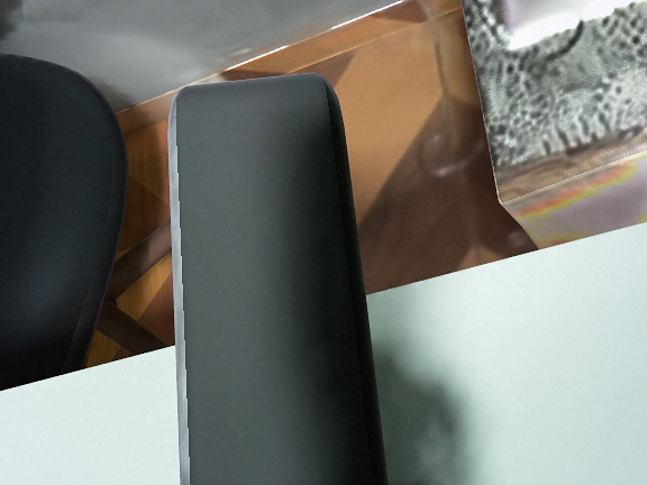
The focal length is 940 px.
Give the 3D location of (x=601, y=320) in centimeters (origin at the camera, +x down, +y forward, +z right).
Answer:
(3.0, 36.9, 10.7)

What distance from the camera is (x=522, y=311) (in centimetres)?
38.3

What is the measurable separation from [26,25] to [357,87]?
1.532ft

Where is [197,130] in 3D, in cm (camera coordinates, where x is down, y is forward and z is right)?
(-2.1, 17.5, -2.3)

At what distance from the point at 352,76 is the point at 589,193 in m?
0.650

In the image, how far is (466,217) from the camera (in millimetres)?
1247

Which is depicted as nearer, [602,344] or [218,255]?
[218,255]

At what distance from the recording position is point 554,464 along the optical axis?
1.177 ft

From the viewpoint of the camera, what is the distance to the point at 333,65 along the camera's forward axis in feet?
4.608

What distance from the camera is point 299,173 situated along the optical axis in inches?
6.72

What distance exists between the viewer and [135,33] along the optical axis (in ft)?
4.233

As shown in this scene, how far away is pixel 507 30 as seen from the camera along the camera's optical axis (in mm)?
817

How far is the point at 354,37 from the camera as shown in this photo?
4.498 feet

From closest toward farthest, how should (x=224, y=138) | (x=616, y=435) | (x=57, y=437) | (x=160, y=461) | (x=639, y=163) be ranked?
(x=224, y=138), (x=616, y=435), (x=160, y=461), (x=57, y=437), (x=639, y=163)

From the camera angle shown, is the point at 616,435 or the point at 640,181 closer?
the point at 616,435

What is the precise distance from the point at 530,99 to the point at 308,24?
0.608 metres

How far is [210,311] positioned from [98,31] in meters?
1.189

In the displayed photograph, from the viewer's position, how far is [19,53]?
1295 millimetres

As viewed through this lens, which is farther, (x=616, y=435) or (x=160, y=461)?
(x=160, y=461)

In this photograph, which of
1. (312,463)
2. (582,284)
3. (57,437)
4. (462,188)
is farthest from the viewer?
(462,188)

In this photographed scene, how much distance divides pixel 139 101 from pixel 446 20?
1.592ft

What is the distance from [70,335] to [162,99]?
592mm

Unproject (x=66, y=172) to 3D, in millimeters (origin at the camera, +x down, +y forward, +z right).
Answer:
(-75, 996, -272)
